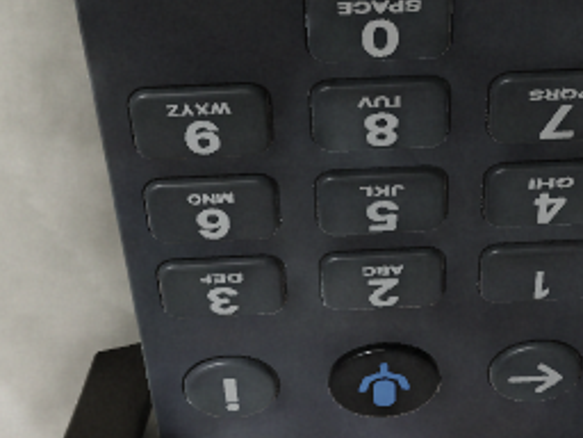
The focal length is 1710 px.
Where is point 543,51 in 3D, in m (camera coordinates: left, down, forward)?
(-0.018, -0.012, 0.125)

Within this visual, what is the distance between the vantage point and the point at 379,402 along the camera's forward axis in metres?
0.155

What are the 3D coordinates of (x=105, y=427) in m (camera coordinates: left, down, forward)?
(0.017, 0.019, 0.156)

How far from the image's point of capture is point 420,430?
0.525 ft

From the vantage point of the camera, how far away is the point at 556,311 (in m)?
0.147

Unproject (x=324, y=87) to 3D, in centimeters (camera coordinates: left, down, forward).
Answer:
(-0.2, -1.0, 12.6)

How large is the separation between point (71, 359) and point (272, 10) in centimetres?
5.8

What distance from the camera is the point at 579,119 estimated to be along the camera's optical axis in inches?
5.08

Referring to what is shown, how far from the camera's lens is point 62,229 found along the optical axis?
158mm

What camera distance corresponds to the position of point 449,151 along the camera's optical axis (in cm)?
13.2

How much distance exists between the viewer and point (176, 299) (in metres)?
0.144

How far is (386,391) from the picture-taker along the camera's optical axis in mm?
154

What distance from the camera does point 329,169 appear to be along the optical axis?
134 millimetres
